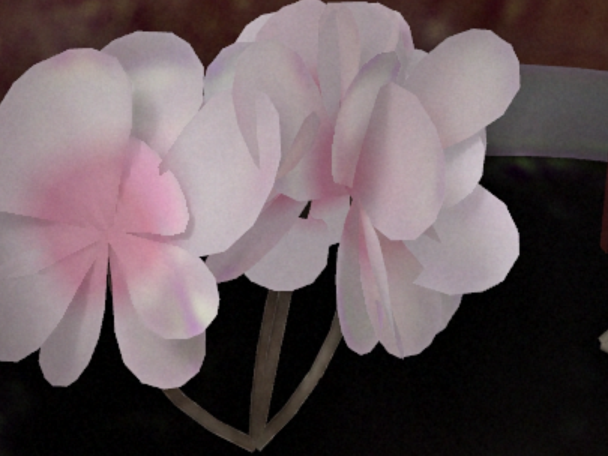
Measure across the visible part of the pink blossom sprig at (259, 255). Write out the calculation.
Actual span ≈ 4.8 cm
Opposite edges: (209, 64), (300, 406)
Span in pixels = √((300 − 209)² + (406 − 64)²) = 354 px
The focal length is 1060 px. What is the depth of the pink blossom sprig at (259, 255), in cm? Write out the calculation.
Depth = focal length × actual span ÷ span in pixels = 1060 × 4.8 ÷ 354 = 14.4 cm
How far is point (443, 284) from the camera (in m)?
0.14
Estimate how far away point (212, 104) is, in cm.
12.2
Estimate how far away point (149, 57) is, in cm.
12.6
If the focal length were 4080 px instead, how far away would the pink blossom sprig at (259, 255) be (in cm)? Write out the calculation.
Depth = focal length × actual span ÷ span in pixels = 4080 × 4.8 ÷ 354 = 55.3 cm
